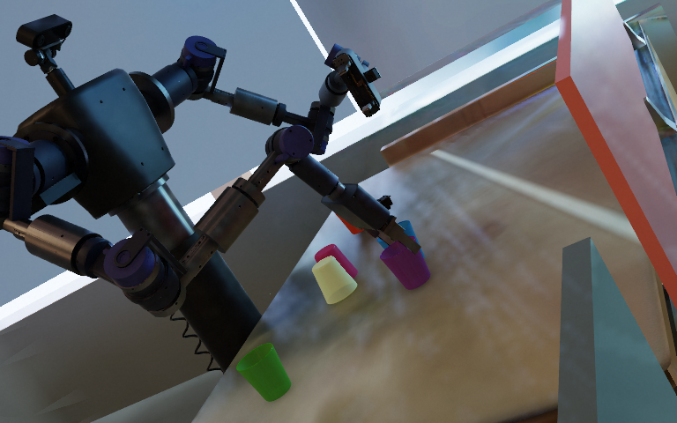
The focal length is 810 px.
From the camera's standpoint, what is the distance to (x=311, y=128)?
235.2 centimetres

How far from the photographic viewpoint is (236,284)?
200.0 centimetres

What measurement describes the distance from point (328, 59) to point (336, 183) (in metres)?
0.624

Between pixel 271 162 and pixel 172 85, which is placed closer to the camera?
pixel 271 162

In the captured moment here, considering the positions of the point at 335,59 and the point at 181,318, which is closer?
the point at 335,59

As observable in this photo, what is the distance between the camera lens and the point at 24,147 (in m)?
1.446

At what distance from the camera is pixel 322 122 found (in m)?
2.336

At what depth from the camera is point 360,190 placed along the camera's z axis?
1.477 m

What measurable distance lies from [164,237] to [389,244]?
22.89 inches

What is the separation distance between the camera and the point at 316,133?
232.5 centimetres

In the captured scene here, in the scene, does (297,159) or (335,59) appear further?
(335,59)

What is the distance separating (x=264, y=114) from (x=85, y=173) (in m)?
0.715

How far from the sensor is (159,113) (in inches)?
82.08

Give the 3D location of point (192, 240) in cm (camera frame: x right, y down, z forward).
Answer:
(-34.6, 6.8, 193.1)

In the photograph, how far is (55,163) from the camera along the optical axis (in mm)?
1633

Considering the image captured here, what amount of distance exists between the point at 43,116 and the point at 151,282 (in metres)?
0.663

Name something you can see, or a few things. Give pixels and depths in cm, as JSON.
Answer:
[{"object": "yellow plastic cup", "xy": [334, 278], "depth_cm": 175.6}, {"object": "green plastic cup", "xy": [265, 360], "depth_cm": 145.7}, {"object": "purple plastic cup", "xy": [407, 262], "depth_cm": 155.6}]

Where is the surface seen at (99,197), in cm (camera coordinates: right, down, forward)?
(-54.5, -3.1, 185.1)
